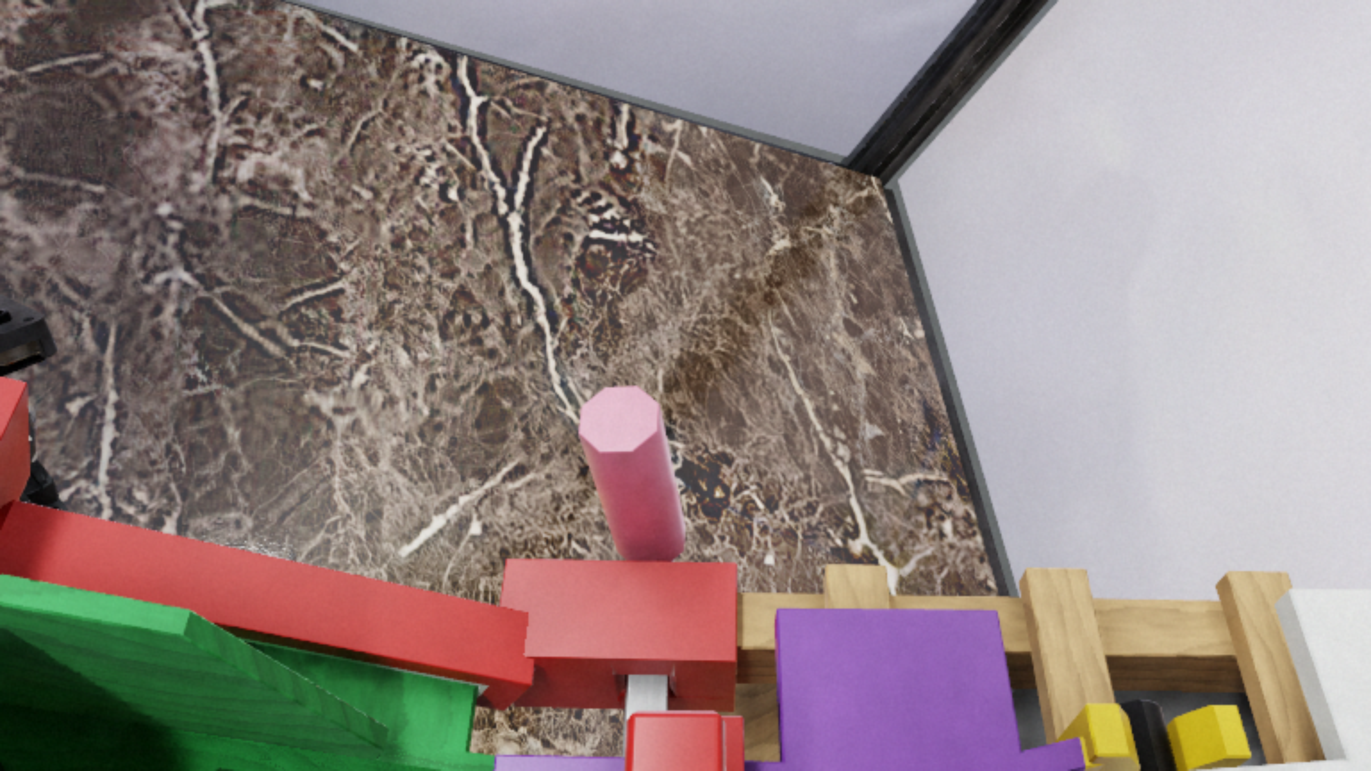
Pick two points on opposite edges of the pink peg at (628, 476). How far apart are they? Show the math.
True size ≈ 1.3 cm
Edges: (594, 484), (672, 467)
Size in the image = sqrt((672 - 594)^2 + (484 - 467)^2) = 80 px
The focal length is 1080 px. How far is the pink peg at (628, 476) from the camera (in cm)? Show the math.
Distance from the camera = focal length * true size / size in the image = 1080 * 1.3 / 80 = 17.6 cm
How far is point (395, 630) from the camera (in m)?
0.165
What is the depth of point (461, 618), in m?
0.170
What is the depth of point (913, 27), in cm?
81.2
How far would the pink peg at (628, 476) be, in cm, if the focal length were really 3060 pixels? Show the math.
Distance from the camera = focal length * true size / size in the image = 3060 * 1.3 / 80 = 49.7 cm
